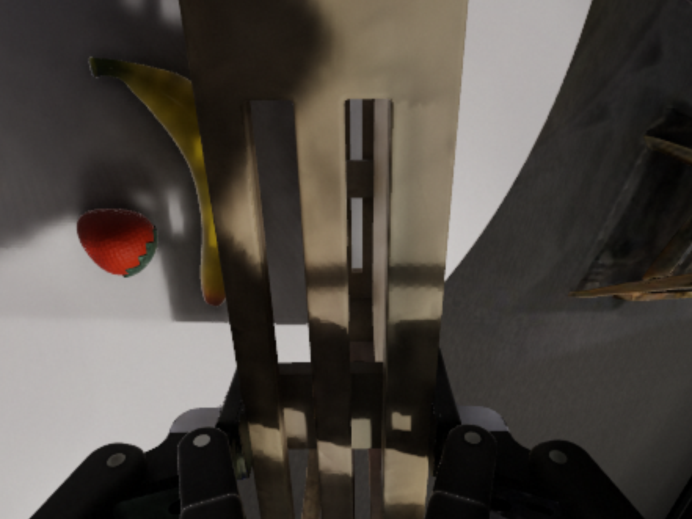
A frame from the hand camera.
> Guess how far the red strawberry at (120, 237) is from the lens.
29.7 centimeters.
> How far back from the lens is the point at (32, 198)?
30.0 centimeters.
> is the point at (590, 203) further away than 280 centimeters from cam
No.
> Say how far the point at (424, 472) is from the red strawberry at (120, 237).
24.3 centimeters.
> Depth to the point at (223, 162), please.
9.9 centimeters.
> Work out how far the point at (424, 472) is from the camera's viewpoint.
13.8 centimeters.
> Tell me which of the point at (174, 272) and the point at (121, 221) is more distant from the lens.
The point at (174, 272).
